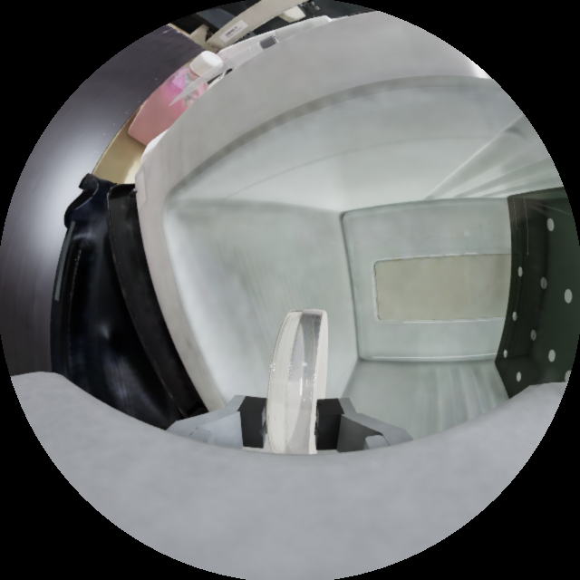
How distant is the spot at pixel (280, 275) from the spot at pixel (344, 352)?
1. 412 millimeters 2. 907 millimeters 3. 85 millimeters 4. 187 millimeters
4
Along the optical axis, what's the offset from the petri dish at (302, 428) to the spot at pixel (344, 352)?
1. 306 millimeters 2. 638 millimeters 3. 442 millimeters 4. 212 millimeters
4
I want the one farther from the camera, the spot at pixel (352, 394) or the spot at pixel (234, 260).
1. the spot at pixel (352, 394) 2. the spot at pixel (234, 260)
1
Please tell me the depth of the spot at pixel (280, 275) as seen from the camera.
1. 63 millimeters 2. 95 millimeters 3. 144 millimeters 4. 42 millimeters
3
